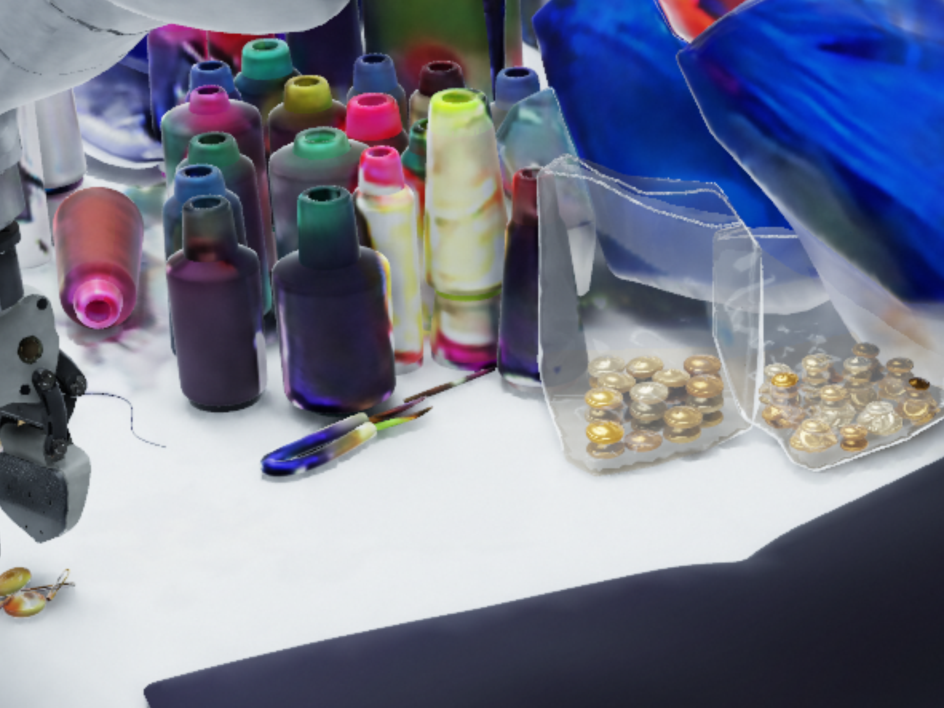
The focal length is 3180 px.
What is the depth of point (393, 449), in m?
1.609
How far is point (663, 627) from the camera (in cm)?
141.9
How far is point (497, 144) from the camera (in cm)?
169.3
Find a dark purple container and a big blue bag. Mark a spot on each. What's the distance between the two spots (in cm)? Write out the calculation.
Dark purple container: at (336, 334), depth: about 160.9 cm
Big blue bag: at (852, 103), depth: about 156.5 cm
Gap across the image: about 28.3 cm
Depth gap = 160.9 - 156.5 = 4.4 cm
Distance = sqrt(gap across the image^2 + depth gap^2) = sqrt(28.3^2 + 4.4^2) = 28.6 cm
